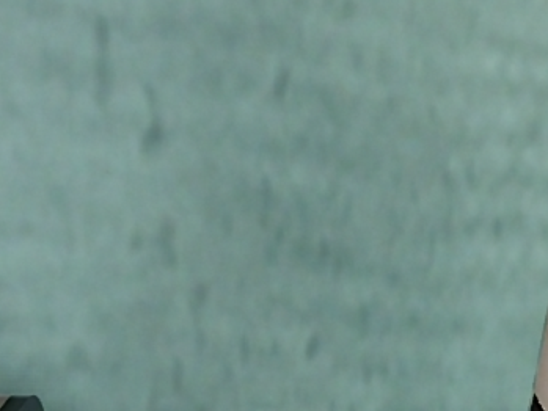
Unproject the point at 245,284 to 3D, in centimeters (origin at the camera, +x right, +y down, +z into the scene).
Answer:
(-0.3, 0.7, 10.0)

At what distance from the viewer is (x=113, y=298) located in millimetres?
101

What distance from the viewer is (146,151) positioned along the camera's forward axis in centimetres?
9.9

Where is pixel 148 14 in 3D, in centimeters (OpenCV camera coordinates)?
(-1.1, -1.7, 9.5)

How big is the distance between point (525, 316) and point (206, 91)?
0.035 metres

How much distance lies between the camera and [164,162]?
9.9 centimetres

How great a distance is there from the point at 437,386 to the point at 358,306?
0.011 m

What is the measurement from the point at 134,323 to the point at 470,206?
0.033 metres

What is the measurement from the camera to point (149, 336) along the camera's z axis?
0.101 m

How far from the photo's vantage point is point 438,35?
9.5 centimetres

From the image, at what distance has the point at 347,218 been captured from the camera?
3.88 inches

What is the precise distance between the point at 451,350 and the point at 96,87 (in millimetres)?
40

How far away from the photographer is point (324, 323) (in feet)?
0.328

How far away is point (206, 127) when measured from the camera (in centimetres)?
9.8

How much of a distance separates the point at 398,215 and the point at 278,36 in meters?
0.019

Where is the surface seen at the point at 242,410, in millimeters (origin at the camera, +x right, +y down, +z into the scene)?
(-3, 19, 101)

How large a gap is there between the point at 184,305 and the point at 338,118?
22 millimetres

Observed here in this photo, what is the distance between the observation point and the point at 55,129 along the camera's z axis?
0.322ft
